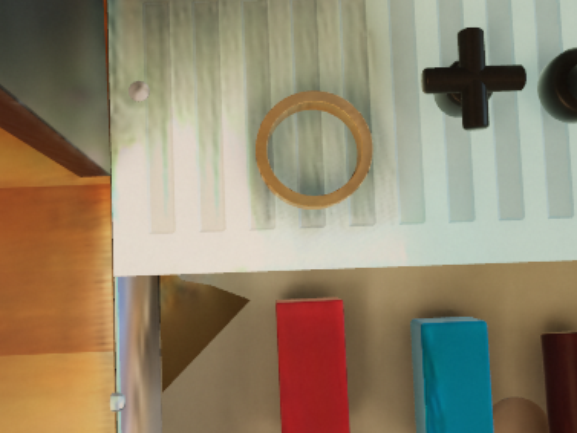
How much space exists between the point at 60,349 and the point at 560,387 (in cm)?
21.7

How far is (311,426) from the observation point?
329 millimetres

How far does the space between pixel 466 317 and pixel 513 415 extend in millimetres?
53

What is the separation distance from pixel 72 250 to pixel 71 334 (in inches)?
1.18

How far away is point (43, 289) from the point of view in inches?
10.57

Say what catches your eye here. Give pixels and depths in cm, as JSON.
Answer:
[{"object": "ring", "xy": [285, 193], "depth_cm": 25.7}, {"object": "red rectangular block", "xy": [309, 346], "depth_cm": 33.1}, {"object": "blue block", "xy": [450, 389], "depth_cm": 33.1}]

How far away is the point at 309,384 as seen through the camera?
33.0 centimetres

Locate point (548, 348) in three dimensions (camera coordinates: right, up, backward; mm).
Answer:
(119, -60, -343)

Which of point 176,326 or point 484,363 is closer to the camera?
point 484,363

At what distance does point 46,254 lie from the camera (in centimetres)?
26.9

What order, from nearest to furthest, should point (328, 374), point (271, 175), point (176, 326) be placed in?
point (271, 175)
point (328, 374)
point (176, 326)

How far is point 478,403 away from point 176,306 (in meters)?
0.145

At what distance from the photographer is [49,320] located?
0.268 m

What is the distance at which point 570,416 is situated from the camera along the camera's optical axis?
336 millimetres

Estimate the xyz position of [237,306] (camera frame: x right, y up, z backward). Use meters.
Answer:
(-0.024, -0.043, -0.360)

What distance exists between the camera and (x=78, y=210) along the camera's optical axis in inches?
10.64

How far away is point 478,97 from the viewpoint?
0.814ft

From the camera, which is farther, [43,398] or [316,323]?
[316,323]
